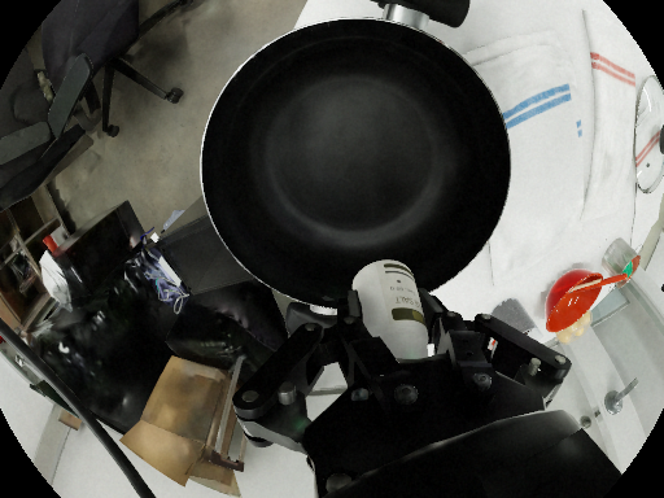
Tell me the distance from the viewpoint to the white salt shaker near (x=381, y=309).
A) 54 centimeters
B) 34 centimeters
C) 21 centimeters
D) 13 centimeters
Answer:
D
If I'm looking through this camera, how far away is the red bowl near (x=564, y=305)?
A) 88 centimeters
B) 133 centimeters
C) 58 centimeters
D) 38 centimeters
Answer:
D
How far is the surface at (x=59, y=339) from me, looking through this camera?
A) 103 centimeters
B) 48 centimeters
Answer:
B
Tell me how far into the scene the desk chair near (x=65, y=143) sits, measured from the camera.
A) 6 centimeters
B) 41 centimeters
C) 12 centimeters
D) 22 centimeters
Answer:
B
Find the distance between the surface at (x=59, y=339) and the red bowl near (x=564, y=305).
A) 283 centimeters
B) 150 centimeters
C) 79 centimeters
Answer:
B
